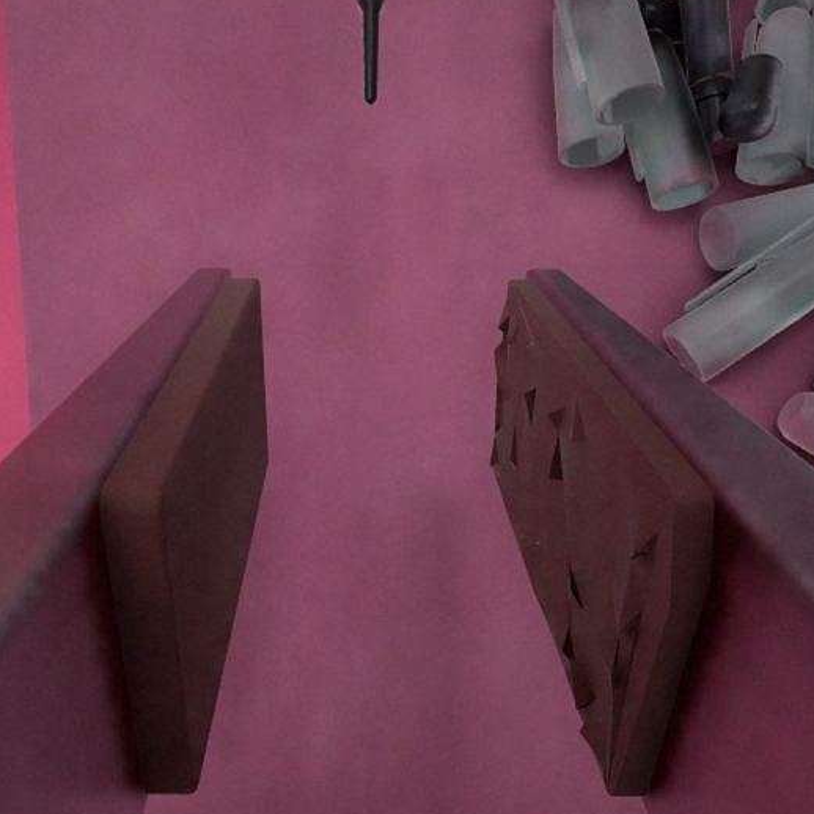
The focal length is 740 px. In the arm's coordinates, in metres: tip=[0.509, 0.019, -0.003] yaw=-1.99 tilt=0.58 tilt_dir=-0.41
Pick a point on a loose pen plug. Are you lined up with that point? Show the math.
Loose pen plug: pixel (756, 101)
Going straight down, the gripper lands at: (369, 432)
Error right in the picture ≈ 0.062 m
Error up in the picture ≈ 0.051 m
Picture right, in the arm's axes = (cos(yaw), sin(yaw)) = (cos(-1.99), sin(-1.99)) = (-0.407, -0.913)
Picture up, in the arm's axes = (-sin(yaw), cos(yaw)) = (0.913, -0.407)
Move = error right × picture right + error up × picture up = 0.062 × (-0.407, -0.913) + 0.051 × (0.913, -0.407) = (0.021, -0.077) m
Target = tip + move = (0.509, 0.019) + (0.021, -0.077) = (0.530, -0.058) m
Distance to move = √(0.021² + (-0.077)²) = 0.080 m
Lined up (within 0.02 m)? 0.080 ≥ 0.02, so no
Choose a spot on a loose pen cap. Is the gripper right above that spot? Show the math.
Loose pen cap: pixel (604, 32)
Going straight down, the gripper lands at: (369, 432)
Error right in the picture ≈ 0.037 m
Error up in the picture ≈ 0.060 m
Picture right, in the arm's axes = (cos(yaw), sin(yaw)) = (cos(-1.99), sin(-1.99)) = (-0.407, -0.913)
Picture up, in the arm's axes = (-sin(yaw), cos(yaw)) = (0.913, -0.407)
Move = error right × picture right + error up × picture up = 0.037 × (-0.407, -0.913) + 0.060 × (0.913, -0.407) = (0.040, -0.058) m
Target = tip + move = (0.509, 0.019) + (0.040, -0.058) = (0.549, -0.039) m
Distance to move = √(0.040² + (-0.058)²) = 0.070 m
Lined up (within 0.02 m)? 0.070 ≥ 0.02, so no
